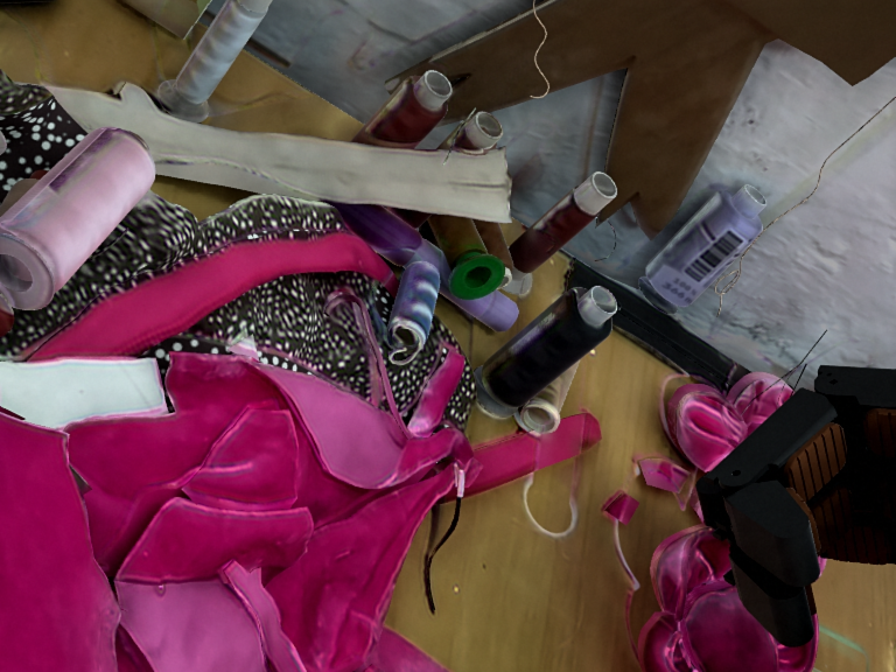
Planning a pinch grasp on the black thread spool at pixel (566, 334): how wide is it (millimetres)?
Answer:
The black thread spool at pixel (566, 334) measures 21 mm across.
